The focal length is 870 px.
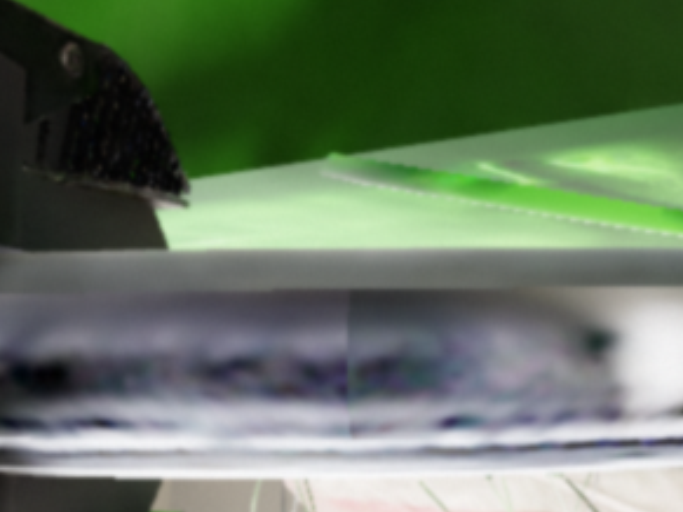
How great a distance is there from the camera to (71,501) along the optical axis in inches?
5.94

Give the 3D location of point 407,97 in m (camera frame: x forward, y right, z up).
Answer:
(0.195, 0.015, 0.035)

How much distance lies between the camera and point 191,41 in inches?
9.66

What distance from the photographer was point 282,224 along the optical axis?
28.0 cm

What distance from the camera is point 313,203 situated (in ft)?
0.819

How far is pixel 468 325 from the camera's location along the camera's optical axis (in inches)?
3.89

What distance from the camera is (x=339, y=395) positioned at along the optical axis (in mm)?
100

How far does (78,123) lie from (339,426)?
0.254 ft

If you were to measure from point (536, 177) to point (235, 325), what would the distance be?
0.122m

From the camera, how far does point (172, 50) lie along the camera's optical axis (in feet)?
0.822

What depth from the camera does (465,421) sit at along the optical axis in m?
0.099

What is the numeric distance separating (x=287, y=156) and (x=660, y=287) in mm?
128

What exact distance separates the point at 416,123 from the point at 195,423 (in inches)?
4.12

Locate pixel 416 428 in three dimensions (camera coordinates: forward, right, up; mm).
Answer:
(101, 9, -20)

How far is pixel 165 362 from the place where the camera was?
10.5 centimetres

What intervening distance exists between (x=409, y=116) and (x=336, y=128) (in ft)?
0.068

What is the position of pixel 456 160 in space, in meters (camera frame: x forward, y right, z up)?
(0.200, 0.027, 0.022)
